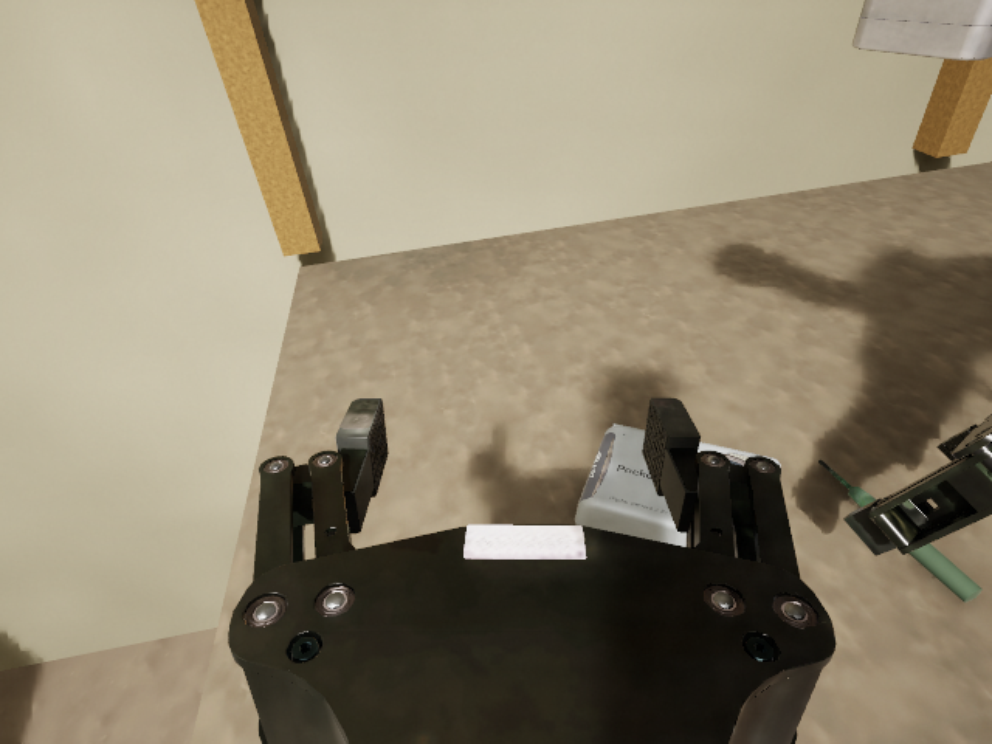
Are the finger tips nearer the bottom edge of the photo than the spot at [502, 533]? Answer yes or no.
no

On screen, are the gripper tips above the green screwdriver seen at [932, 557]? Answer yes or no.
yes

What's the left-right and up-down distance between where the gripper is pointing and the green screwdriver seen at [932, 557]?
right 20.5 cm, down 12.3 cm

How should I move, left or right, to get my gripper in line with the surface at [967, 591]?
right

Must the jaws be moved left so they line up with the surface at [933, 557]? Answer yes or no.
no

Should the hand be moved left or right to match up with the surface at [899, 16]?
right

